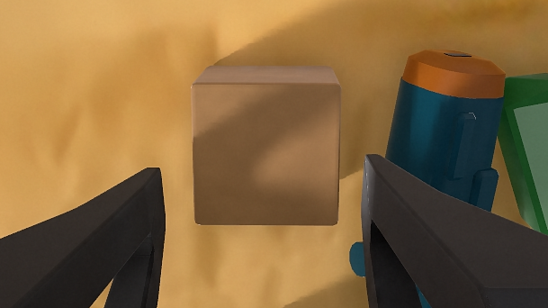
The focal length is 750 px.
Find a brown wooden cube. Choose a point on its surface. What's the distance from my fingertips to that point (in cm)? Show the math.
Where the fingertips would meet: at (262, 187), depth ≈ 15.0 cm
Brown wooden cube: at (242, 113), depth ≈ 15.0 cm
Forward = object depth − fingertip depth = 15.0 − 15.0 = 0.0 cm
Right of the fingertips ≈ -0.4 cm
Down from the fingertips ≈ -1.5 cm
Total distance = √(forward² + right² + down²) = √(0.0² + (-0.4)² + (-1.5)²) = 1.6 cm
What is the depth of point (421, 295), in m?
0.172
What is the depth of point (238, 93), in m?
0.149
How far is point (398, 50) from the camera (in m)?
0.177
